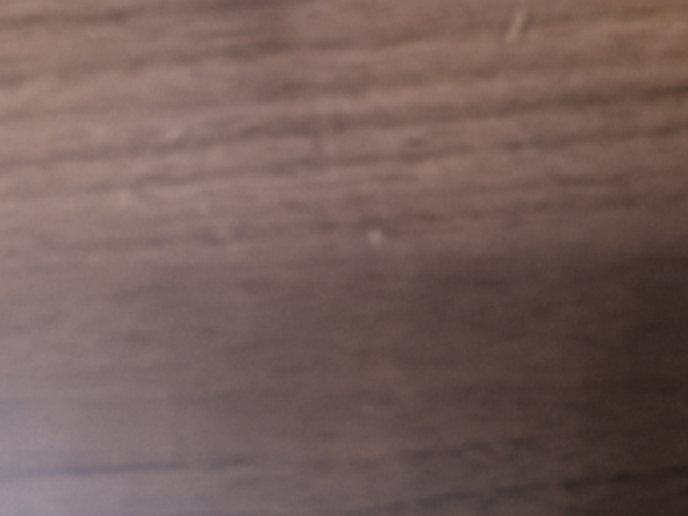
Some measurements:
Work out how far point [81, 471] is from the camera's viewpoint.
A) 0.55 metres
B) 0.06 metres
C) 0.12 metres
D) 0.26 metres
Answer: D
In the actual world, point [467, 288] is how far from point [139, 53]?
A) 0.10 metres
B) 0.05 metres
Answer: B
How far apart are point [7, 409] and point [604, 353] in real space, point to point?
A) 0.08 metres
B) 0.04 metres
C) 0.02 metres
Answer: A
